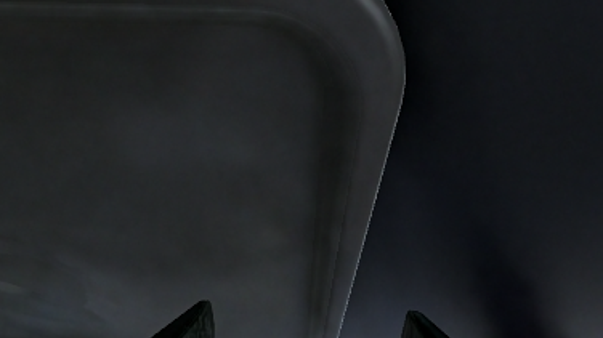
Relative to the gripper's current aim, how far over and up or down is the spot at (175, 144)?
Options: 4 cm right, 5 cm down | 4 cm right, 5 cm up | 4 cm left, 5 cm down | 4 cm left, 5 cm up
4 cm left, 5 cm up
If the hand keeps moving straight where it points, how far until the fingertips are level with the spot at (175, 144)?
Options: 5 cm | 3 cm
3 cm
